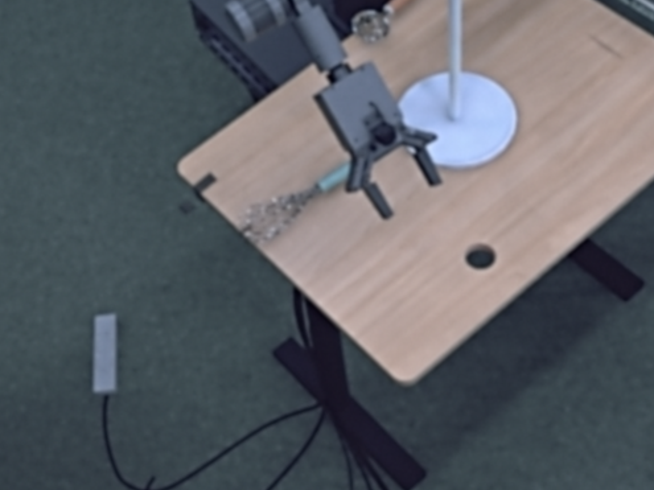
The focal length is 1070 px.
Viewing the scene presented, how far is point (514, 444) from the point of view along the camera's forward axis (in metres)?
2.282

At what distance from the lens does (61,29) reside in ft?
10.057

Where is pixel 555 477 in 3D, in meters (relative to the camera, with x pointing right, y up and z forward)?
(0.467, -0.478, 2.237)

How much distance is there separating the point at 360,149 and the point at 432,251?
0.316 metres

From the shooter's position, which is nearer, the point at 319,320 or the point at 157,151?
the point at 319,320

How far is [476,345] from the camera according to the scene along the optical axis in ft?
7.919

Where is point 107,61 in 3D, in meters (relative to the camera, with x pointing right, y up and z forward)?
(-0.616, 0.516, 2.981)

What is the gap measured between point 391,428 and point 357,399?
101 millimetres

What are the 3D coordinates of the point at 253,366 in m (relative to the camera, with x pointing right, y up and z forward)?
(-0.169, -0.276, 2.428)

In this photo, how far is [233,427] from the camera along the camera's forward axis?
2.350 metres

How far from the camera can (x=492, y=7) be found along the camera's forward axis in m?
2.055

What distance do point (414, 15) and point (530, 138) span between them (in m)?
0.361

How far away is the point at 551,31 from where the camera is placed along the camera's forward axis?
2010 millimetres

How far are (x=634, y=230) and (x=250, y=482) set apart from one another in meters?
1.060

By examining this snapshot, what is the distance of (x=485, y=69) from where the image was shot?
77.73 inches

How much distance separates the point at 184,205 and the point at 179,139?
3.097ft

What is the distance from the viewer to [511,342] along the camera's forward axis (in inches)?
94.91

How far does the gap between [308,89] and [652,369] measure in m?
0.985

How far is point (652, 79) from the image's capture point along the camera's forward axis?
6.327 ft
